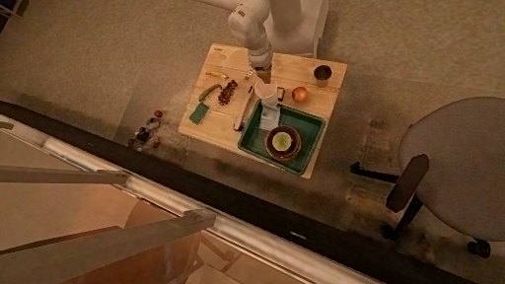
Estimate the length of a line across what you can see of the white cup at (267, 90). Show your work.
True size ≈ 11.6 cm
Opposite edges: (258, 81), (278, 100)
Apparent size = sqrt((278 - 258)^2 + (100 - 81)^2) = 28 px
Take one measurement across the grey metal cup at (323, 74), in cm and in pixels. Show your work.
True size ≈ 10.0 cm
Opposite edges: (323, 65), (323, 87)
Apparent size = 87 - 65 = 22 px
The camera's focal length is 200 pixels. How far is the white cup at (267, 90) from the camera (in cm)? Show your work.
Depth = focal length * true size / apparent size = 200 * 11.6 / 28 = 82.9 cm
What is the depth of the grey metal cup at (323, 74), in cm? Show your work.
Depth = focal length * true size / apparent size = 200 * 10.0 / 22 = 90.9 cm
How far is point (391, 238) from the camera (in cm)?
104.9
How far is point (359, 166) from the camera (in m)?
1.187
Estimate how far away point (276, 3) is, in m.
1.016
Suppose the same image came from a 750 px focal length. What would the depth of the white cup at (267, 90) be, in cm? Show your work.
Depth = focal length * true size / apparent size = 750 * 11.6 / 28 = 310.7 cm
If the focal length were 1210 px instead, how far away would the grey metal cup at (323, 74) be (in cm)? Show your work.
Depth = focal length * true size / apparent size = 1210 * 10.0 / 22 = 550.0 cm
